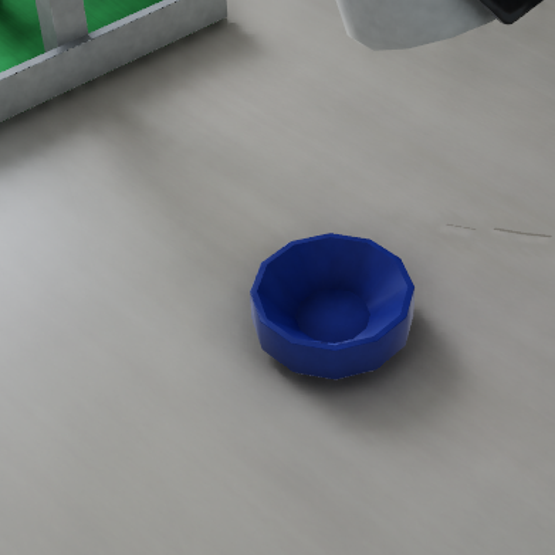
[request] distance between the blue dish @ (365, 301) and the white dish @ (402, 3) (cm)? Roughly is fine. Answer in a sentence.
[reply] The real-world distance between the blue dish @ (365, 301) and the white dish @ (402, 3) is approximately 14cm.
[request] For the point at (331, 463) and the white dish @ (402, 3), whose distance to the camera is larger? Answer in a sentence.
[reply] Comparing how far the point at (331, 463) and the white dish @ (402, 3) are from the camera, the farther is the point at (331, 463).
[request] Need depth of the blue dish @ (365, 301) from the camera. (in cm) Roughly is fine. Answer in a sentence.
[reply] Relative to the camera, the blue dish @ (365, 301) sits at a depth of 50cm.
[request] Compute the depth of the point at (294, 102) in camera coordinates. (in cm) Roughly is fine. Tell me briefly.
[reply] The point at (294, 102) is at a depth of 59cm.
[request] Tell me if the point at (332, 117) is farther away than the point at (382, 386).
[reply] yes
[request] camera to the point at (129, 242) distance pls
(in cm) Roughly is fine. Tell me briefly.
[reply] The depth of the point at (129, 242) is 53cm.
[request] What distance separates the point at (406, 249) from the camera (cm)? Roughly is fine. Answer in a sentence.
[reply] In this image, the depth of the point at (406, 249) is roughly 52cm.
[request] From this vantage point, how far off is the point at (110, 312) (cm)? Roughly is fine. Tell me briefly.
[reply] The point at (110, 312) sits 51cm from the camera.
